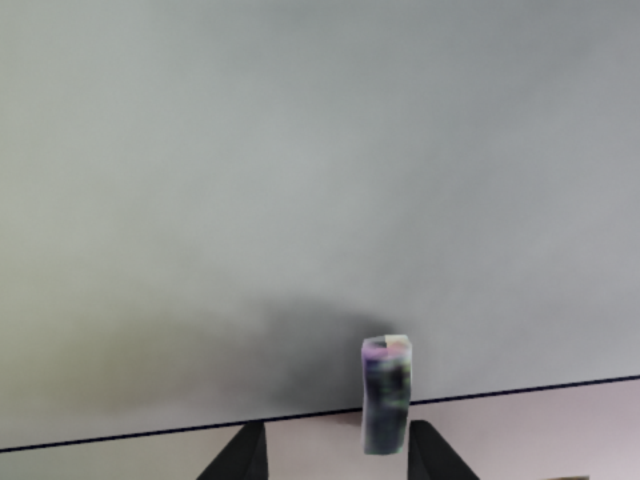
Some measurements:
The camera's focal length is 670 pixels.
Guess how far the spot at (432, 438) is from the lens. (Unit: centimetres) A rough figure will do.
approx. 10 cm

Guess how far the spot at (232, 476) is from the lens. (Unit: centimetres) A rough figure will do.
approx. 9 cm

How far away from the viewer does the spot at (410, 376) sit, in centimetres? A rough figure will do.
approx. 10 cm

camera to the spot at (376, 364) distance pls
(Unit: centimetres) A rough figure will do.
approx. 10 cm

